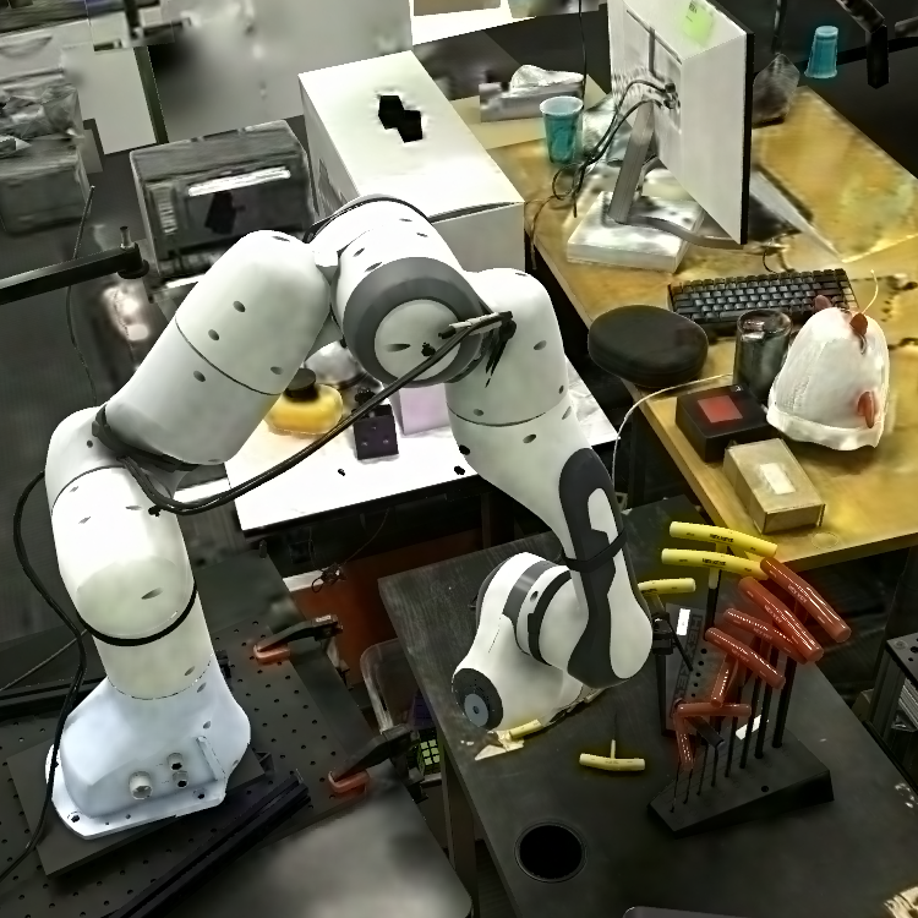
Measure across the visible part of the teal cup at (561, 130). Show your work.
Physical span ≈ 14.1 cm
Opposite edges: (561, 96), (561, 164)
Span in pixels = 164 − 96 = 68 px
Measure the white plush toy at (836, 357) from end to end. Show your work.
Physical span ≈ 19.9 cm
Opposite edges: (819, 444), (846, 309)
Span in pixels = √((846 − 819)² + (444 − 309)²) = 138 px
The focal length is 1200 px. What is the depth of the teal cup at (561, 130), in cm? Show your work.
Depth = focal length × physical span ÷ span in pixels = 1200 × 14.1 ÷ 68 = 248.8 cm
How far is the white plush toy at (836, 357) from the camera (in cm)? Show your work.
Depth = focal length × physical span ÷ span in pixels = 1200 × 19.9 ÷ 138 = 173.0 cm
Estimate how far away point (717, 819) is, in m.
1.41
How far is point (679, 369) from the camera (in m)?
1.97
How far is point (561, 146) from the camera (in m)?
2.62
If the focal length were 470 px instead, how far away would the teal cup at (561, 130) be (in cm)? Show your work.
Depth = focal length × physical span ÷ span in pixels = 470 × 14.1 ÷ 68 = 97.5 cm
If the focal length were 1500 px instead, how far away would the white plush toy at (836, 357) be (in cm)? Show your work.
Depth = focal length × physical span ÷ span in pixels = 1500 × 19.9 ÷ 138 = 216.3 cm
